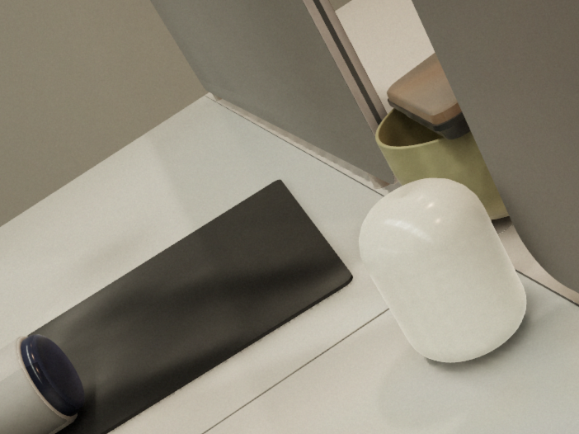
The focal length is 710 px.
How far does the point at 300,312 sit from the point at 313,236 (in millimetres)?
125

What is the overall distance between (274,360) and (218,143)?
2.539 feet

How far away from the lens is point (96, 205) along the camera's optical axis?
4.429 ft

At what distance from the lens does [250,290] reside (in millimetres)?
637

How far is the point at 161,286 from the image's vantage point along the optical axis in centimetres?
76.7

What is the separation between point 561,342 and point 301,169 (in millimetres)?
524

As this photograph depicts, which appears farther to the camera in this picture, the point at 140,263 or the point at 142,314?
the point at 140,263

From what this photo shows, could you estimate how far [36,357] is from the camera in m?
0.561

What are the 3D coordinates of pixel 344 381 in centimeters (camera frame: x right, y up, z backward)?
(3.5, -10.5, -45.0)

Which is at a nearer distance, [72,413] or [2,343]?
[72,413]

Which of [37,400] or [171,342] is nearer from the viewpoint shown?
[37,400]

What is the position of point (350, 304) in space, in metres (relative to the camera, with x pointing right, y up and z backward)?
(0.046, -0.066, -0.528)

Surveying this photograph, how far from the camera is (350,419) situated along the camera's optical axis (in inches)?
16.32

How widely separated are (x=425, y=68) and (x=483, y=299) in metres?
0.231

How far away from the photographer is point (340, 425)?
41.5 centimetres

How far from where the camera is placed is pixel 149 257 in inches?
35.04

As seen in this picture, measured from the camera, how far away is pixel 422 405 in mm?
393
